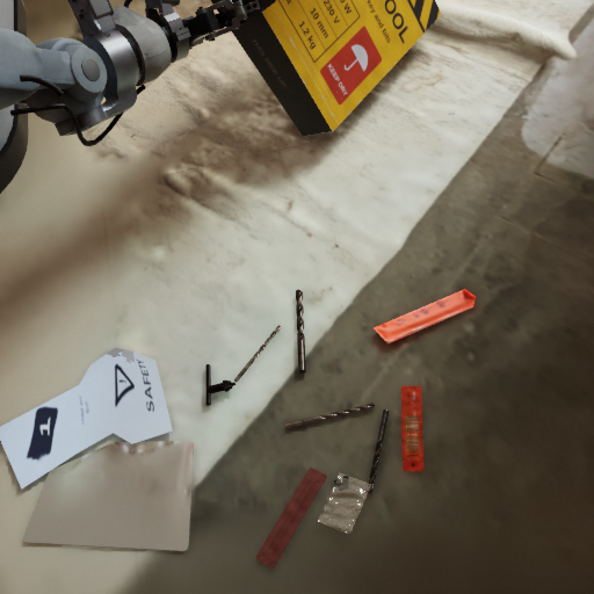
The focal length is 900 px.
Input: How far back from the lens is the orange plastic sleeve near x=400, y=323?
Output: about 109.7 cm
Input: For this image, determine the depth of the small plastic bag near x=343, y=504.
Output: about 97.2 cm
Input: Check whether the distance from the camera to the greyish beige sheet near x=121, y=501 is below 200 cm. Return a boolean.
Output: true
Input: How far back from the lens is the black chuck key near x=215, y=389?
Output: about 107.1 cm
